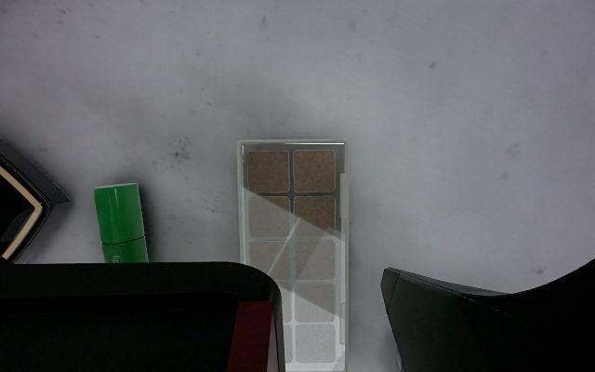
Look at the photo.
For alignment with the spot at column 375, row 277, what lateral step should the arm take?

Around 4.2 centimetres to the right.

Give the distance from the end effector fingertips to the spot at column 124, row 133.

That's about 11.3 centimetres.

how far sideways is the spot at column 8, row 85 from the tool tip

For the spot at column 8, row 85: 14.7 centimetres to the left.

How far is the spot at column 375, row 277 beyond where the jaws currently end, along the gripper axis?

2.2 centimetres from the fingertips.

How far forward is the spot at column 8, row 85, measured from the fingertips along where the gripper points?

Approx. 6.9 centimetres.

